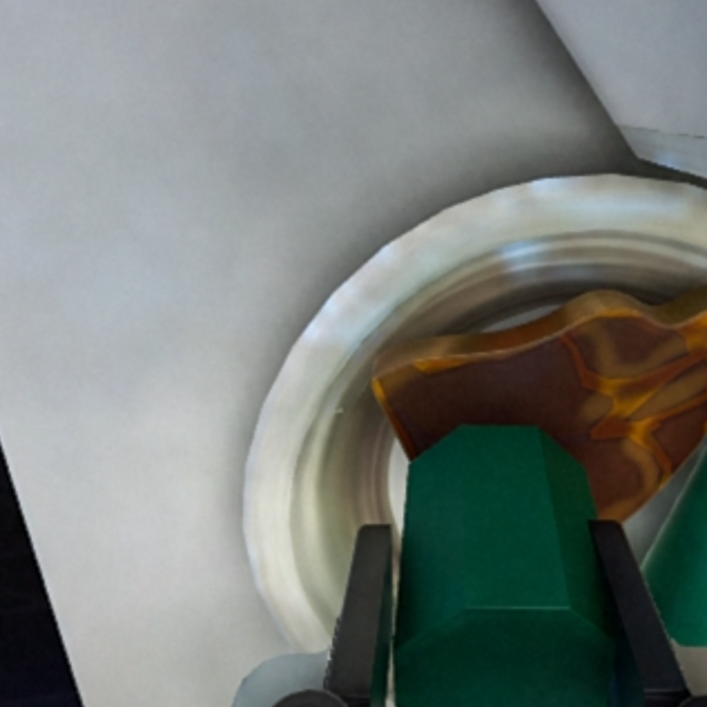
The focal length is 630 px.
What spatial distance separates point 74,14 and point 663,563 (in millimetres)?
173

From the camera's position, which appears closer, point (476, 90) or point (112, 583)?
point (476, 90)

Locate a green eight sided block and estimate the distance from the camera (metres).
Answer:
(498, 529), 0.108 metres

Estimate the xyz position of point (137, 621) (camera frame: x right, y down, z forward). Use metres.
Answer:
(-0.053, 0.068, 0.192)

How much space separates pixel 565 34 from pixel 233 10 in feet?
0.222

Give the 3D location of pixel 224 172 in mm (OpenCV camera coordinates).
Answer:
(-26, -41, 140)

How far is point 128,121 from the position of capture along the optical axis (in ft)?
0.457

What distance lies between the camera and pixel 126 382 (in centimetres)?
16.4

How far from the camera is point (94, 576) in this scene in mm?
188

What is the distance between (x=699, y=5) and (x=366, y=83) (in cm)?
8.2

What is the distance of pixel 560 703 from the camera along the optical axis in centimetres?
10.9

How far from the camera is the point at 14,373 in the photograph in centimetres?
16.7

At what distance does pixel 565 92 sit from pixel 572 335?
0.051m

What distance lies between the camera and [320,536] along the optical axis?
0.159 meters

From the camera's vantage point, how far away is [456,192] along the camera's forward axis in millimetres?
134

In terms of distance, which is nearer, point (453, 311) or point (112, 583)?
point (453, 311)

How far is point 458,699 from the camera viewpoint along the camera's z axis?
11.1 cm
